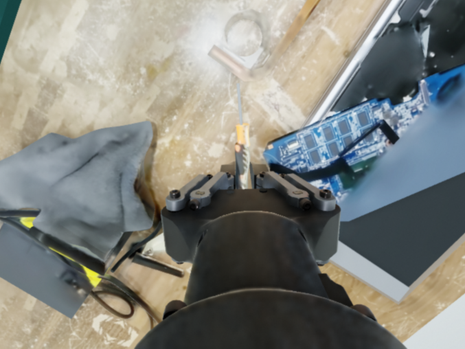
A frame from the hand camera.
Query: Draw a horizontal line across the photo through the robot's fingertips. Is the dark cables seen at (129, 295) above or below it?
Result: The dark cables seen at (129, 295) appears below the robot's fingertips in the photo.
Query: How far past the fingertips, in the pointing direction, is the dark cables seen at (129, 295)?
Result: 1.2 cm forward.
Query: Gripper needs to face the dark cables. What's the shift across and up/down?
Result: 14.2 cm left and 18.6 cm down to line up with the dark cables.
